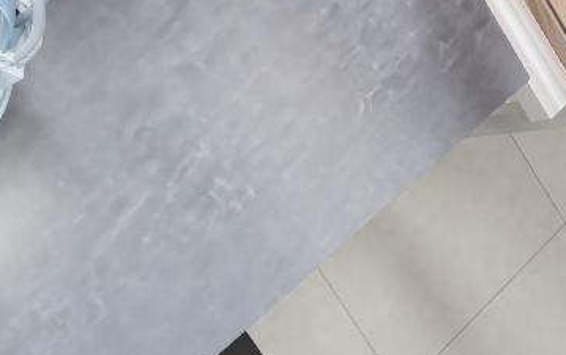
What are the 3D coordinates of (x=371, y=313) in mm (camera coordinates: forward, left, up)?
(1567, -186, -288)

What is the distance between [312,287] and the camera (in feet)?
4.952

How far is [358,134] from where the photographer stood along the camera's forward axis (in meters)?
0.683

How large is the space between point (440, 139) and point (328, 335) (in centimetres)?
88.1

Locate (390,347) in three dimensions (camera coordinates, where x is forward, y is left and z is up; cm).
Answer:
(158.4, -22.7, -36.3)

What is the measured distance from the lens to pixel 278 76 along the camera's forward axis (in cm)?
64.8

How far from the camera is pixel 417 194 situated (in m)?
1.627

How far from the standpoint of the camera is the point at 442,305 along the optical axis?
1645 mm

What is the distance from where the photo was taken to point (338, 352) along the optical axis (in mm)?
1530

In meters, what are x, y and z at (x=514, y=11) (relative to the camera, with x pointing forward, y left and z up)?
(0.829, -0.268, 0.193)

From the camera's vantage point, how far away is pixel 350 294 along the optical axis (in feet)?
5.076

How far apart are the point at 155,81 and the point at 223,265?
17.1 cm

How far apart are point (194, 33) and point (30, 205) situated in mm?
204

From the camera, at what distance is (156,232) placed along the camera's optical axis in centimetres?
59.6

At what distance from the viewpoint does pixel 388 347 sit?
1582 millimetres
